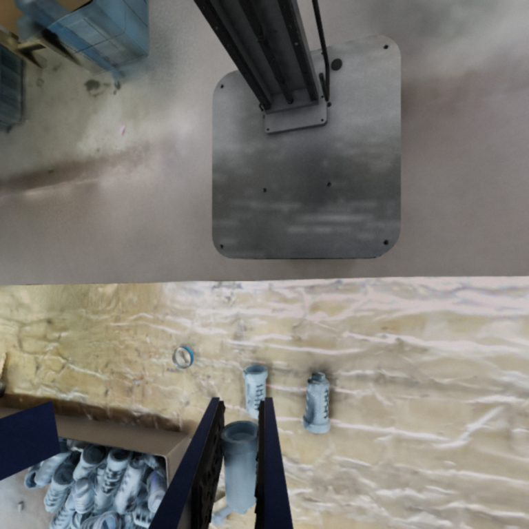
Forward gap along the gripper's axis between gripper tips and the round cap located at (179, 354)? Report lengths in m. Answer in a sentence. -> Counting only the direction the gripper points, the round cap located at (179, 354) is ahead of the jaw tips by 0.096 metres.
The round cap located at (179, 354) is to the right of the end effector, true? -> No.
